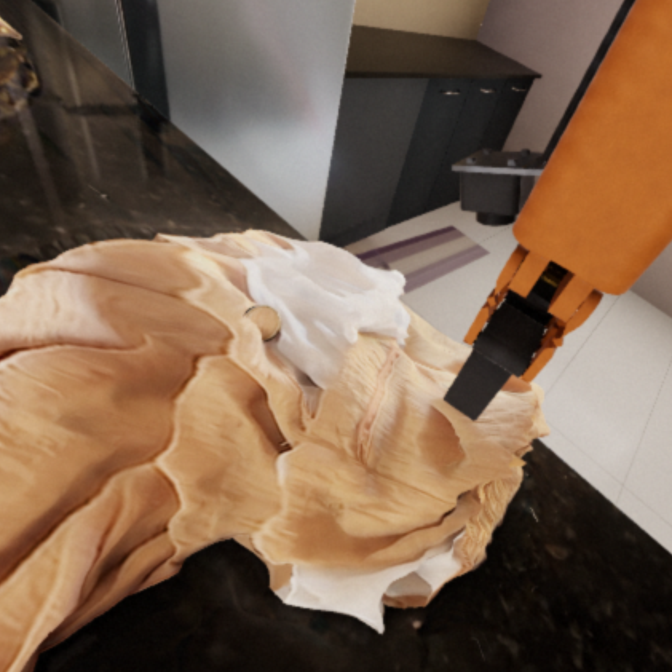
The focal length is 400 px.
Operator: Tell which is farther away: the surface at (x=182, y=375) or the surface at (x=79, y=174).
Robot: The surface at (x=79, y=174)
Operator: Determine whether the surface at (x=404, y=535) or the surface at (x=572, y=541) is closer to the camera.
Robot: The surface at (x=404, y=535)
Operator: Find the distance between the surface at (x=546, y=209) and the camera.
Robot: Approx. 10.1 centimeters
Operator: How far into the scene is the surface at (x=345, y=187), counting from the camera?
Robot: Approx. 188.6 centimeters
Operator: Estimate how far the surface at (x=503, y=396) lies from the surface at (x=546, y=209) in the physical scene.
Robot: Approx. 18.7 centimeters
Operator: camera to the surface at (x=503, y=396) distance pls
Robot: Approx. 26.1 centimeters
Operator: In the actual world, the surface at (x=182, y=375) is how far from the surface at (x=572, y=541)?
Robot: Approx. 27.4 centimeters
